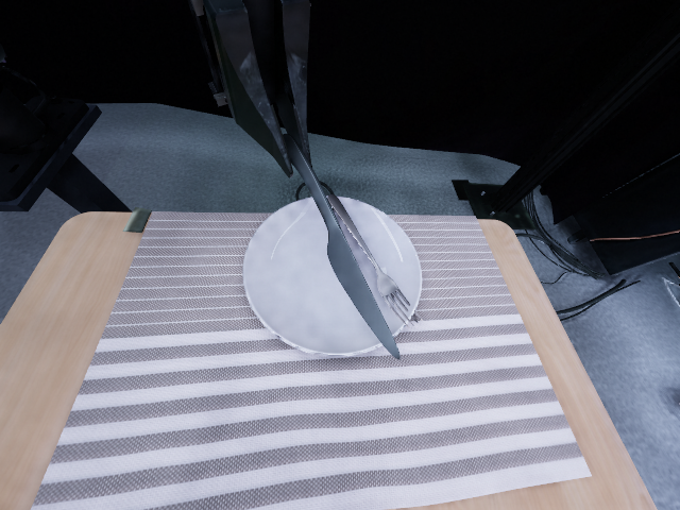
1. How far does point (279, 374) lie from the point of view of this shot?
0.222 m
2. How far does the table knife at (338, 245) lie from the point of view of this shot?
0.196 m
3. How far does the silver fork at (385, 289) lie from the point of view of this shot?
0.266 m
4. How far does point (524, 202) lie from the point of view of this shot?
1.279 m
5. How far does point (121, 431) lie from the point of view of this shot?
0.188 m
6. How far does point (425, 491) lie from the point of view of this shot?
0.193 m
7. Who's closer to the camera, point (441, 125) or point (133, 238)?
point (133, 238)
